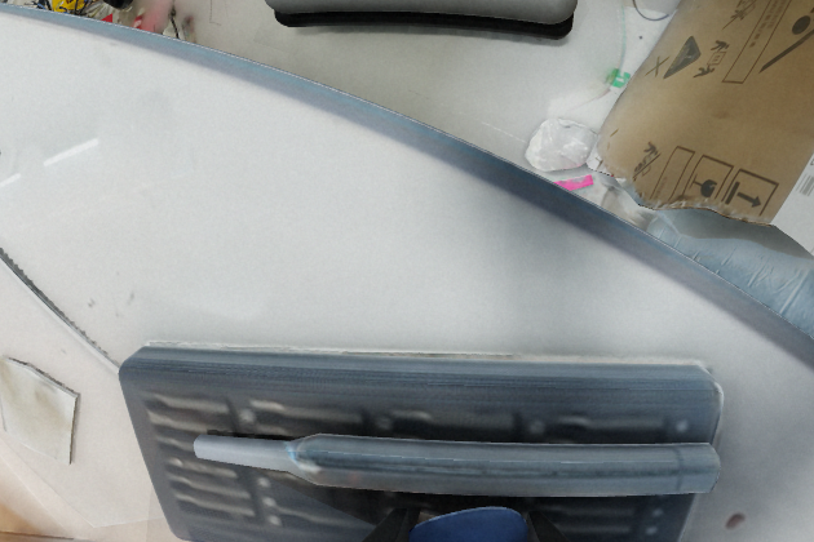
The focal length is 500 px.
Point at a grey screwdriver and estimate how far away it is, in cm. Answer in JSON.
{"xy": [313, 451], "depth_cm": 10.5}
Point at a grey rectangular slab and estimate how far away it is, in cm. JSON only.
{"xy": [368, 407], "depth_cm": 10.9}
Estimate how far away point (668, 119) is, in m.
0.617
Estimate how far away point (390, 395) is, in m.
0.108
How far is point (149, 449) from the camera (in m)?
0.117
